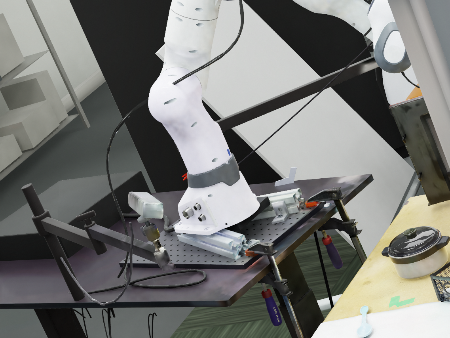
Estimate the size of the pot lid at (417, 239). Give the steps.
Actual span ≈ 12.2 cm
Opposite edges: (387, 249), (440, 232)
Span in the image = √((440 − 387)² + (249 − 232)²) = 56 px
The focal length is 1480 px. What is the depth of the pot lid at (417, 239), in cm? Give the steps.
Distance = focal length × actual span / span in the image = 1480 × 12.2 / 56 = 322.4 cm
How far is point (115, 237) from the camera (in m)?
3.087
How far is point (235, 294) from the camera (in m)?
3.243
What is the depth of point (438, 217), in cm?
350.9
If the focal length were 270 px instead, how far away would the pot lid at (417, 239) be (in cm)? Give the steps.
Distance = focal length × actual span / span in the image = 270 × 12.2 / 56 = 58.8 cm
